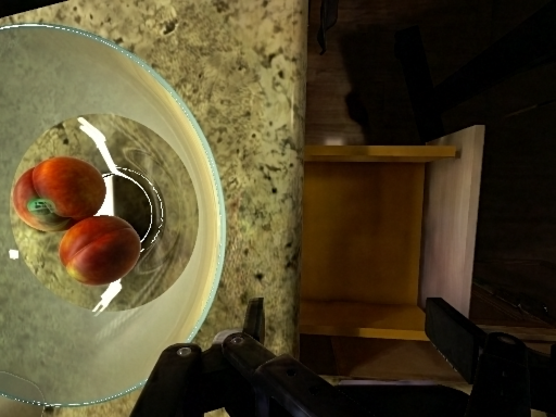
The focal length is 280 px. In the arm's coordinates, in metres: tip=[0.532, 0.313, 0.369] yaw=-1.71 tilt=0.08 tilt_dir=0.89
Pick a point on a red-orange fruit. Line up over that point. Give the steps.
Red-orange fruit: pixel (74, 194)
Spot straight below the gripper: (312, 228)
Error right in the image ≈ -0.224 m
Error up in the image ≈ 0.063 m
Image right, in the arm's axes = (cos(yaw), sin(yaw)) = (cos(-1.71), sin(-1.71)) = (-0.139, -0.990)
Image up, in the arm's axes = (-sin(yaw), cos(yaw)) = (0.990, -0.139)
Move = error right × image right + error up × image up = -0.224 × (-0.139, -0.990) + 0.063 × (0.990, -0.139) = (0.094, 0.213) m
Target = tip + move = (0.532, 0.313) + (0.094, 0.213) = (0.626, 0.526) m
Length of the move = √(0.094² + 0.213²) = 0.233 m
Lined up already (within 0.02 m)? 0.233 ≥ 0.02, so no
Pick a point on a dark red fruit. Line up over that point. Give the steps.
Dark red fruit: pixel (95, 247)
Spot straight below the gripper: (312, 228)
Error right in the image ≈ -0.203 m
Error up in the image ≈ 0.016 m (measured parallel to the ground, though from here the point appears below the landing spot)
Image right, in the arm's axes = (cos(yaw), sin(yaw)) = (cos(-1.71), sin(-1.71)) = (-0.139, -0.990)
Image up, in the arm's axes = (-sin(yaw), cos(yaw)) = (0.990, -0.139)
Move = error right × image right + error up × image up = -0.203 × (-0.139, -0.990) + 0.016 × (0.990, -0.139) = (0.044, 0.199) m
Target = tip + move = (0.532, 0.313) + (0.044, 0.199) = (0.576, 0.512) m
Length of the move = √(0.044² + 0.199²) = 0.204 m
Lined up already (within 0.02 m)? 0.204 ≥ 0.02, so no
